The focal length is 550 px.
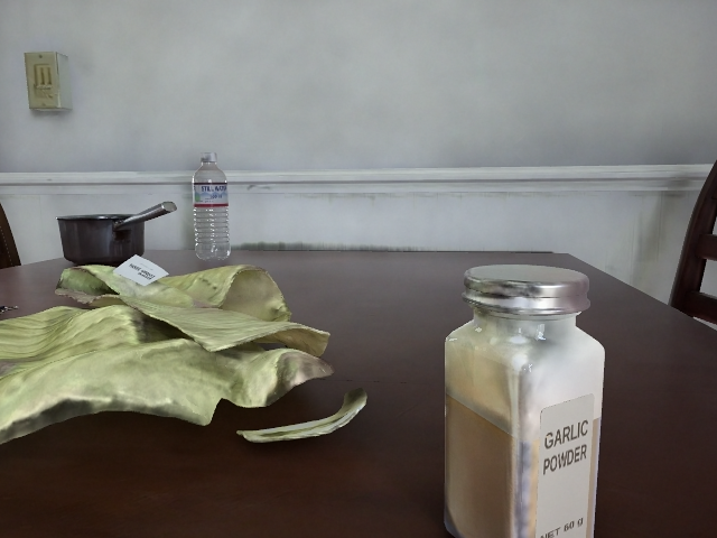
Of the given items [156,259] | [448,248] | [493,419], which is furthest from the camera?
[448,248]

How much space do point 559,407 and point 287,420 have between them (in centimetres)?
18.4

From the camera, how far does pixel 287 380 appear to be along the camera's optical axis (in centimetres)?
27.5

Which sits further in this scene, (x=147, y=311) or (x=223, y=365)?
(x=147, y=311)

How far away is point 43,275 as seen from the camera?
2.845ft

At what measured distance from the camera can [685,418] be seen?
1.051 ft

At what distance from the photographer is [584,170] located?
3.462ft

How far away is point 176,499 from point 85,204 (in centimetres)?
114.7

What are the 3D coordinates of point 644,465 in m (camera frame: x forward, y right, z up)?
(0.268, 0.140, -0.096)

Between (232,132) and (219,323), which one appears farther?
(232,132)

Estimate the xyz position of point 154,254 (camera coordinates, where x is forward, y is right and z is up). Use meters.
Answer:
(1.109, -0.411, 0.028)

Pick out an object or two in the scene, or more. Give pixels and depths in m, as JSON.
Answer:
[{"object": "pot", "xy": [93, 237], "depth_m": 0.943}, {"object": "clear water bottle", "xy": [208, 249], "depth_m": 1.003}, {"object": "yellow-green cloth", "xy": [195, 354], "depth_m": 0.294}]

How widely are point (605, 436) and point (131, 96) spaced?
3.867 ft

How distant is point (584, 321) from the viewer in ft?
1.80

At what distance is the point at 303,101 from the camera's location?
113.2cm

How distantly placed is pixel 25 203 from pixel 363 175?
781mm

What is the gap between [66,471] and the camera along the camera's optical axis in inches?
10.59

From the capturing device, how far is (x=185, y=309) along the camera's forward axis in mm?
385
